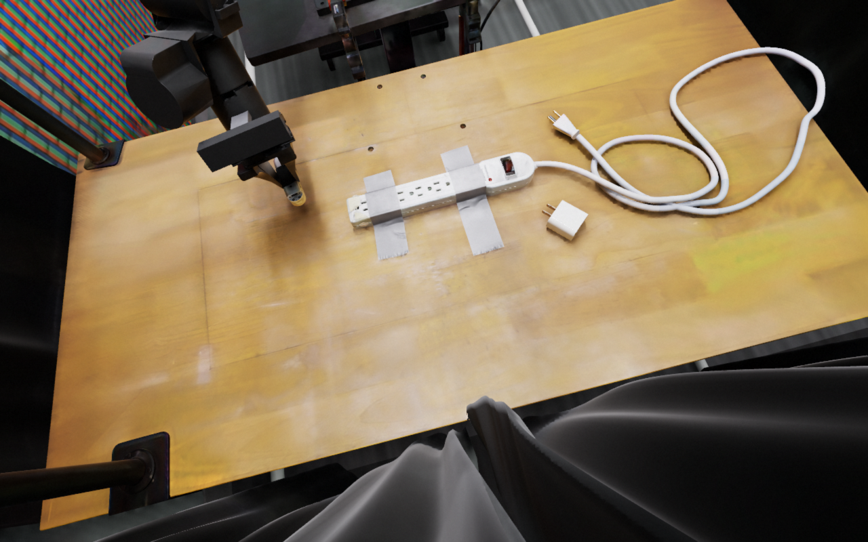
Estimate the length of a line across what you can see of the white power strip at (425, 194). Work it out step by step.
Real span ≈ 8.5 cm
Endpoints: (398, 201), (453, 187)
Span in the image = √((453 − 398)² + (201 − 187)²) = 57 px
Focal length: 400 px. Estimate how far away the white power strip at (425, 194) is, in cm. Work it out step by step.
Depth = focal length × real span / span in the image = 400 × 8.5 / 57 = 59.6 cm
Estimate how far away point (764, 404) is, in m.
0.192
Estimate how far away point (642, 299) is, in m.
0.542
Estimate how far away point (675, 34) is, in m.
0.692
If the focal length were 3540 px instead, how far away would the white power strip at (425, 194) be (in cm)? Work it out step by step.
Depth = focal length × real span / span in the image = 3540 × 8.5 / 57 = 527.9 cm
